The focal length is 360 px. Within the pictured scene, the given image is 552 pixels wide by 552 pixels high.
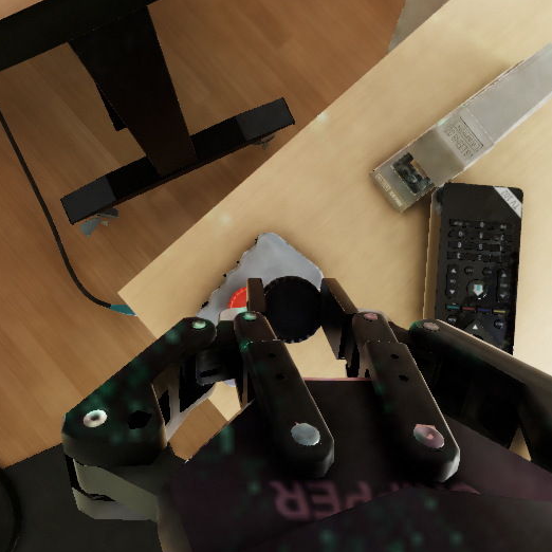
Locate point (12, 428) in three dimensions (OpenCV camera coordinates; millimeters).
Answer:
(-764, 429, 913)

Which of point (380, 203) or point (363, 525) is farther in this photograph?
point (380, 203)

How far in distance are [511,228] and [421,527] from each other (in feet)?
0.89

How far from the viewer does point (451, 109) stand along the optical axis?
0.29m

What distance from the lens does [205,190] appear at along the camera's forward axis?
1003 millimetres

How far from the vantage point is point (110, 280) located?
37.82 inches

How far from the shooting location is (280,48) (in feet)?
3.42

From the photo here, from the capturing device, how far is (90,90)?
0.97 m

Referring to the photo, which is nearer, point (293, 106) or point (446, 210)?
point (446, 210)

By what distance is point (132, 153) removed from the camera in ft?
3.21

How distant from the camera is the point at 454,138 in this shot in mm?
230

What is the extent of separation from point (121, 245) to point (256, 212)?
824mm

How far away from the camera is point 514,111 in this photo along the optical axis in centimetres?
24.5

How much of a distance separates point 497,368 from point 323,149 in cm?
21.3

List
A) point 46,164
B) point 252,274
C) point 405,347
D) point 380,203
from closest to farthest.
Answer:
point 405,347 → point 252,274 → point 380,203 → point 46,164

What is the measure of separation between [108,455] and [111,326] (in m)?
0.99

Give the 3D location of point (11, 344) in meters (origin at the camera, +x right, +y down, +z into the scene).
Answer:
(-0.774, 0.191, 0.919)
